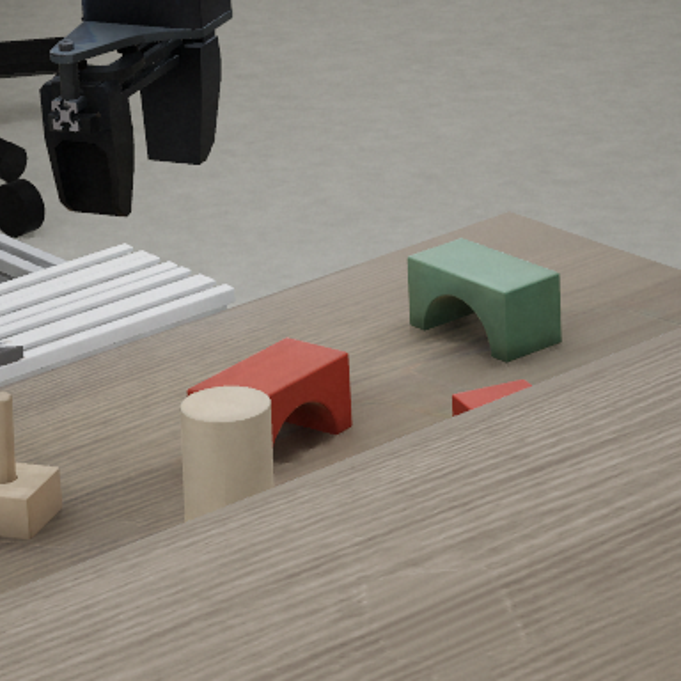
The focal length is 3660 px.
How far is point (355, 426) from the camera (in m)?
1.400
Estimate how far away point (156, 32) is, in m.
1.246
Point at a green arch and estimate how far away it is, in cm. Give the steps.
Location: (470, 284)
Opposite edges: (407, 272), (561, 328)
Apparent span = √((561 − 407)² + (328 − 272)²) = 164 px
True span ≈ 6.8 cm
Depth = focal length × true span / apparent span = 3660 × 6.8 / 164 = 151.8 cm
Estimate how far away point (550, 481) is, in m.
1.017
